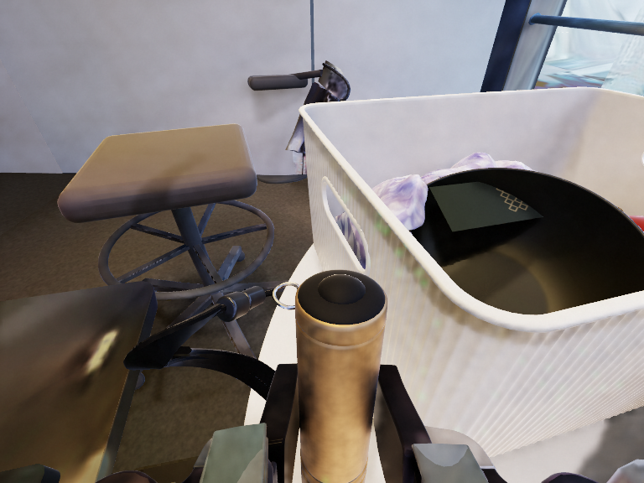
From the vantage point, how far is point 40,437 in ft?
0.731

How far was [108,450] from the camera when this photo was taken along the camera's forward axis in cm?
21.9

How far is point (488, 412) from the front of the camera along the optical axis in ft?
0.455

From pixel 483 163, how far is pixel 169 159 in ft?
2.327

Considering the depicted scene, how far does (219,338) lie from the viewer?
1.162 m

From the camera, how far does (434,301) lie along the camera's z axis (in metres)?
0.121

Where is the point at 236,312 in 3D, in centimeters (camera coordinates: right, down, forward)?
(-1.8, 1.5, 6.6)

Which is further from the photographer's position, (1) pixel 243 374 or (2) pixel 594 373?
(2) pixel 594 373

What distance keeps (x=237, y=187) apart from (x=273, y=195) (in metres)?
1.314

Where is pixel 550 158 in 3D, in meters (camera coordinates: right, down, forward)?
(0.317, -0.116, 0.435)

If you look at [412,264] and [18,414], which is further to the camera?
[18,414]

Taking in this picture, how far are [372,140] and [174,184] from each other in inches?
19.58

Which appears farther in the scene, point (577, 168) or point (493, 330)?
point (577, 168)

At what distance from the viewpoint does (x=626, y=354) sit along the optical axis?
0.439ft

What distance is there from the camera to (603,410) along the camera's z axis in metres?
0.197

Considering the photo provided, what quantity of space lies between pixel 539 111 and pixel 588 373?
36.9cm

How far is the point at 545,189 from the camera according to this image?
0.818 feet
